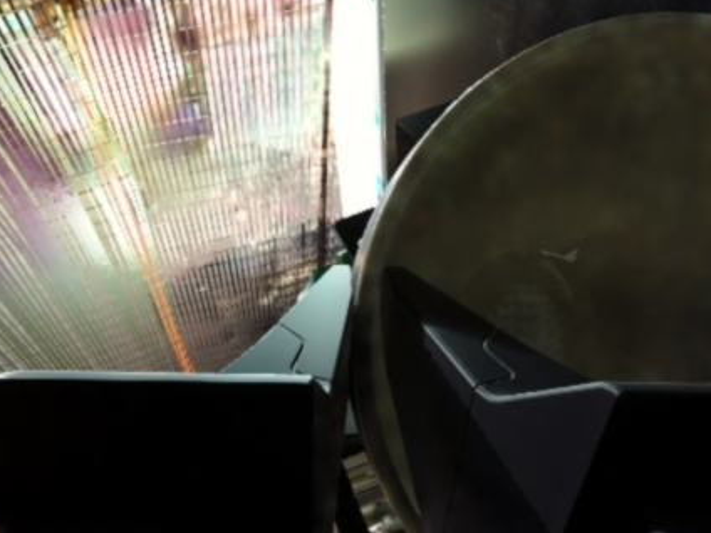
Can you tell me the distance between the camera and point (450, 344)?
7.3 cm

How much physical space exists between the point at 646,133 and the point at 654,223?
0.026 meters

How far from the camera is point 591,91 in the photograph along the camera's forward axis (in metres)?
0.119

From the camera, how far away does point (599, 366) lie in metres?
0.154

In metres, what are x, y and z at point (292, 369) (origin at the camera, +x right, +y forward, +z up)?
(-0.008, 0.064, -0.013)

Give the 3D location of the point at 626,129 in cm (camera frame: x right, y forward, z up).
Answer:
(6.0, 13.1, 3.0)

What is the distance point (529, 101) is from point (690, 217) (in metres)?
0.057

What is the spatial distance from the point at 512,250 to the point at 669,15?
0.221 ft

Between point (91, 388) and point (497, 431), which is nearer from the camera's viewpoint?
point (91, 388)

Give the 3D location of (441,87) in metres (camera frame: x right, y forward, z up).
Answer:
(0.075, 0.520, 0.164)

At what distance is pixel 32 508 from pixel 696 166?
14.7 centimetres

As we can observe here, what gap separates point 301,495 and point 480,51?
0.450 meters

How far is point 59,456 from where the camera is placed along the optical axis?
38 mm

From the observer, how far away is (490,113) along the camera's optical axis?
111mm

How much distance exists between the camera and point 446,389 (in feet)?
0.233

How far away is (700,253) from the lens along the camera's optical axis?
0.143 metres

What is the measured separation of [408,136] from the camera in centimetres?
35.1

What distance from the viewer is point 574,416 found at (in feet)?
0.143

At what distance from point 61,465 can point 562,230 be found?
0.460 ft
